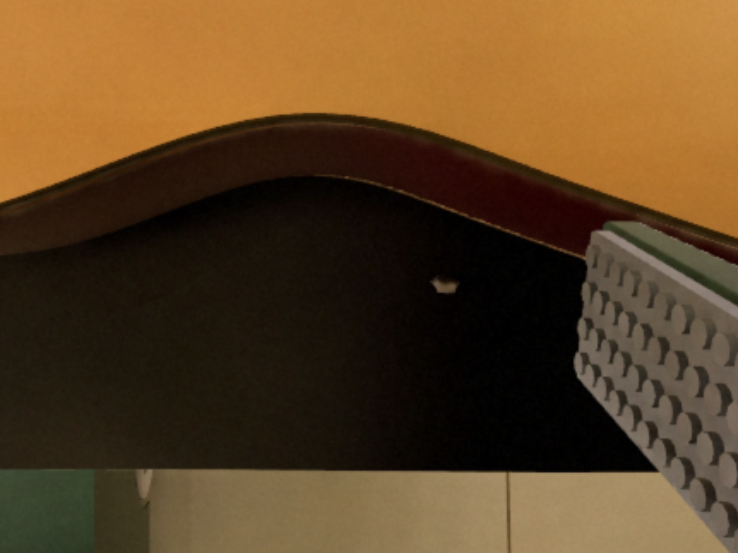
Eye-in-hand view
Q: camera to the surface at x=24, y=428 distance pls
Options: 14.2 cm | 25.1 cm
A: 25.1 cm
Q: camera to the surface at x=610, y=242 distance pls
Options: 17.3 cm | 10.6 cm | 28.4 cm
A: 10.6 cm
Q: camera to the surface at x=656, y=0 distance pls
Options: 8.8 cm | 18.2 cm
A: 18.2 cm
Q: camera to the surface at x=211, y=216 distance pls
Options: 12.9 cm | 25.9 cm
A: 25.9 cm
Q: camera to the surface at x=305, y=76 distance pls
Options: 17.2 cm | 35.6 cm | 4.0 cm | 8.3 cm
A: 17.2 cm
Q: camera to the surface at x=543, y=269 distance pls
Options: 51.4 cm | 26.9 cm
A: 26.9 cm
